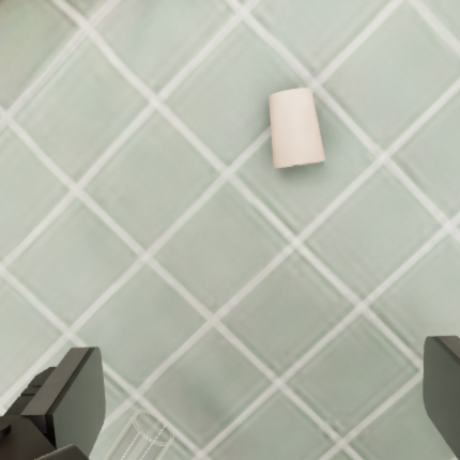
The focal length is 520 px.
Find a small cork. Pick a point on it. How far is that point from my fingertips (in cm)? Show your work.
Where the fingertips would meet: pixel (260, 365), depth ≈ 14.6 cm
Small cork: pixel (304, 136), depth ≈ 18.7 cm
Ahead = object depth − fingertip depth = 18.7 − 14.6 = 4.1 cm
Right of the fingertips ≈ 1.9 cm
Down from the fingertips ≈ -7.1 cm
Distance = √(ahead² + right² + down²) = √(4.1² + 1.9² + (-7.1)²) = 8.4 cm
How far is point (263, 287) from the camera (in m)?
0.216
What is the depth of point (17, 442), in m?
0.092
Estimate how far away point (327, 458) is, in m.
0.227
